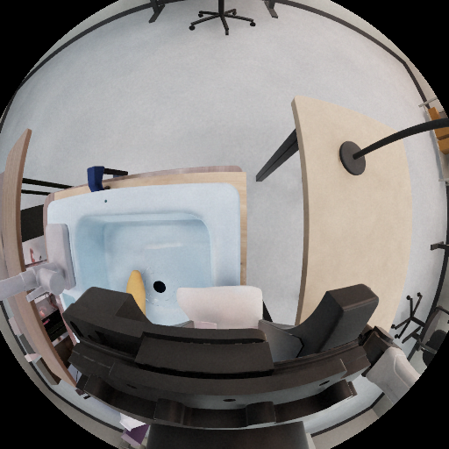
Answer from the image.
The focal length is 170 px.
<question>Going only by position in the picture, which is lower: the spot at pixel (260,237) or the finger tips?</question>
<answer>The finger tips</answer>
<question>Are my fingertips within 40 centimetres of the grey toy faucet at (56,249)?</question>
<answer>Yes</answer>
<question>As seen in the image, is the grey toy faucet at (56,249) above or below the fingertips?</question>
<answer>Above</answer>
